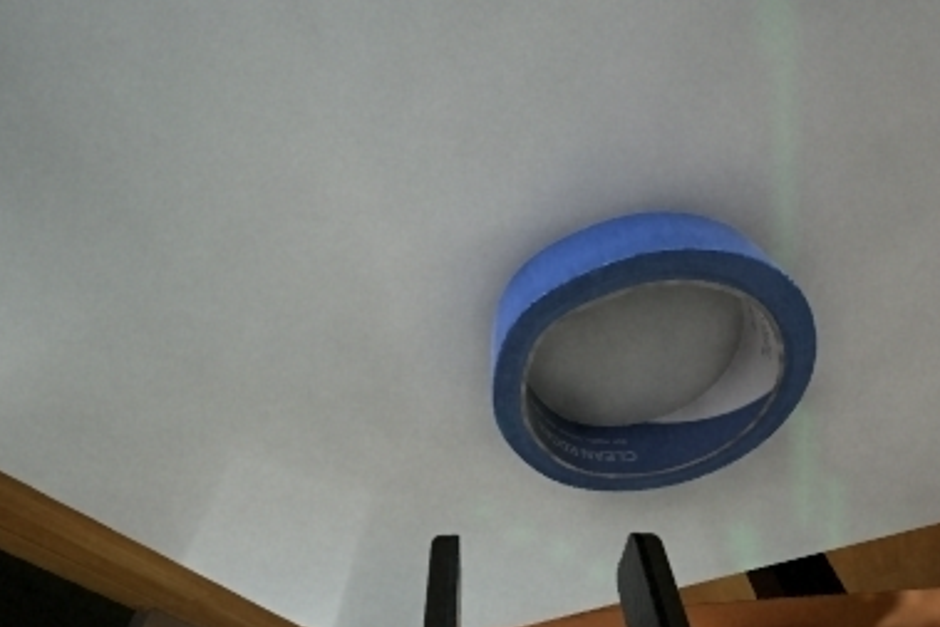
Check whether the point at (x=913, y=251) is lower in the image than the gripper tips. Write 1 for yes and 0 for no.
0.
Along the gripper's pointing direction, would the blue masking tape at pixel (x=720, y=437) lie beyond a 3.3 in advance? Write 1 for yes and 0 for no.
0
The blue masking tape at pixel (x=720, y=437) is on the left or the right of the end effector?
Right.
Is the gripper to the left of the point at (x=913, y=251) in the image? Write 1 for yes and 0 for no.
1
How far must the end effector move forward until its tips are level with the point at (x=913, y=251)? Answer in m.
0.071 m.
